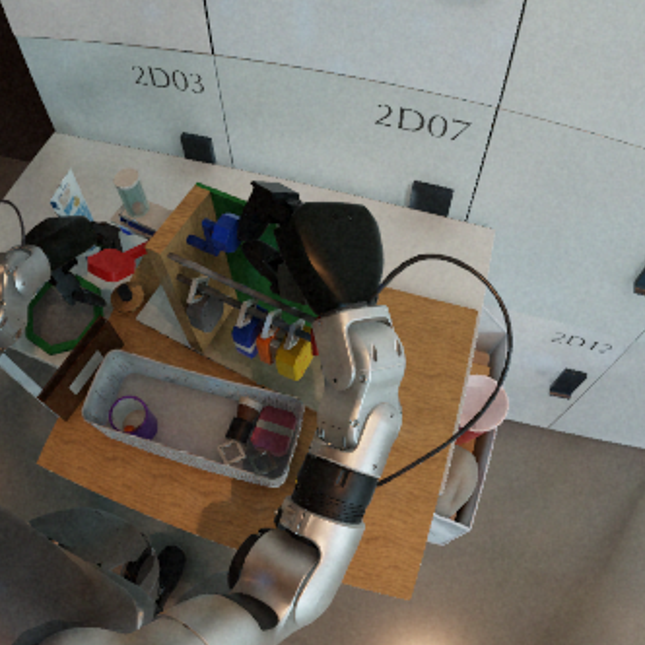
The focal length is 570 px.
Please tell me the depth of the dark brown box at x=59, y=399 as seen from the camera.
A) 426 millimeters B) 632 millimeters C) 287 millimeters D) 193 millimeters
-> B)
Work out how far the grey basket at x=187, y=440 is from the camera's viewpoint.
A) 4323 millimeters B) 1229 millimeters C) 2305 millimeters D) 655 millimeters
-> D)
Is the pink block at x=272, y=422 nearer to the point the photo was taken from than pixel x=350, y=632?
A) Yes B) No
-> A)
Report the depth value at pixel x=515, y=325.
A) 1038 millimeters B) 718 millimeters
-> A)
